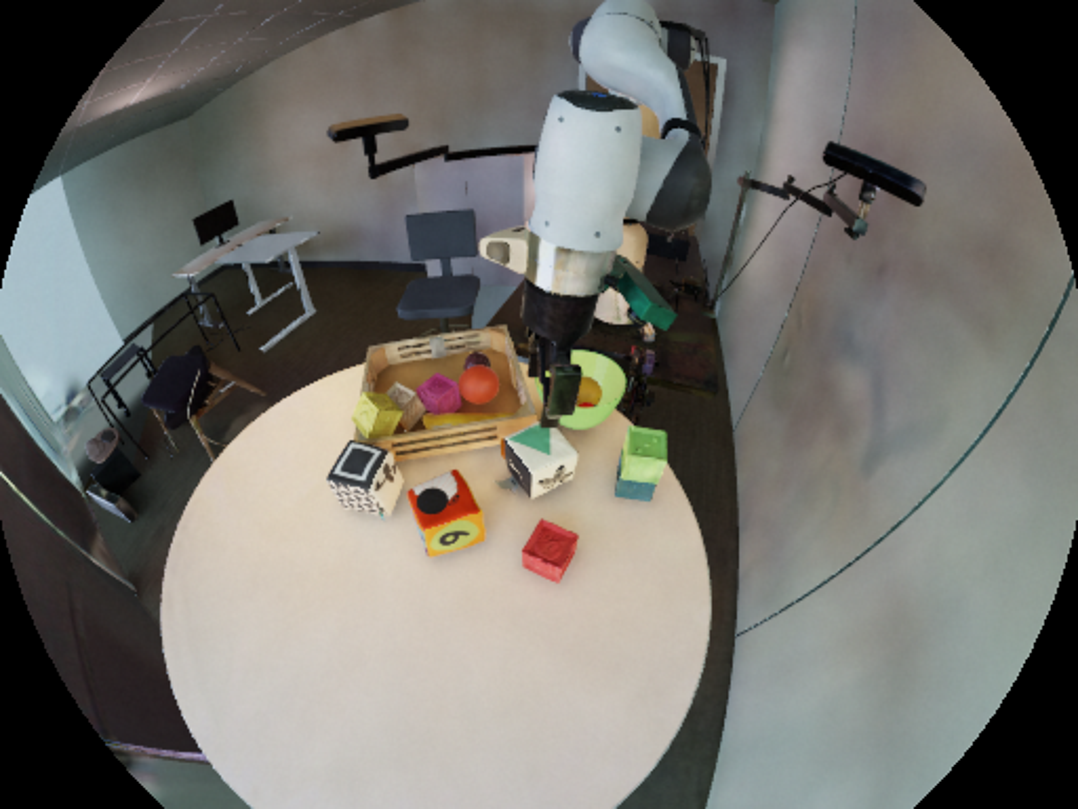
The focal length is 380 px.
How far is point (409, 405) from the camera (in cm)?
61.7
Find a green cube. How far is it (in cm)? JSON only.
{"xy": [653, 443], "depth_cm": 49.2}
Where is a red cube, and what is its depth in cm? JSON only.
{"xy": [556, 542], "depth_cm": 44.6}
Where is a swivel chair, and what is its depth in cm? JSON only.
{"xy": [424, 302], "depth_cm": 188.6}
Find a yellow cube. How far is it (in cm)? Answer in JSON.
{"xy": [386, 418], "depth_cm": 56.6}
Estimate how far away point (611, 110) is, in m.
0.22
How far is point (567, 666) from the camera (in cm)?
37.3
